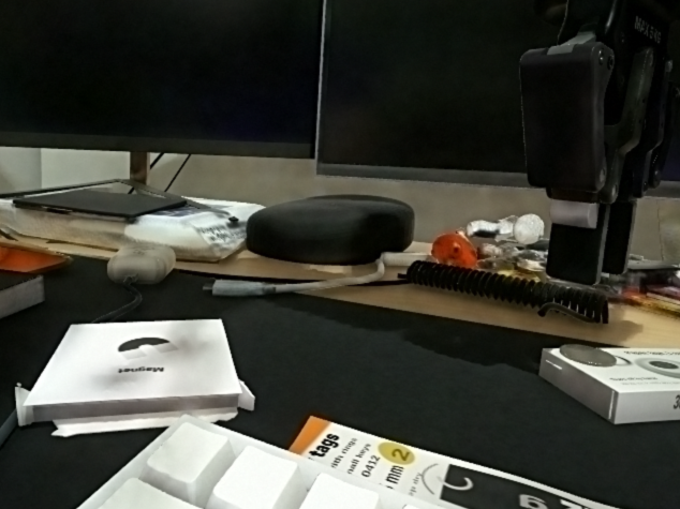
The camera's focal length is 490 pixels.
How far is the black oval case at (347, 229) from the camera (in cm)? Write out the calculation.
Physical span ≈ 19.0 cm
Edges: (245, 229), (414, 229)
Span in pixels = 414 - 245 = 169 px
Distance from the camera = focal length * physical span / span in pixels = 490 * 19.0 / 169 = 55.1 cm
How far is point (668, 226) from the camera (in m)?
0.512
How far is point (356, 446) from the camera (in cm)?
18.0
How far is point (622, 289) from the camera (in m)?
0.440
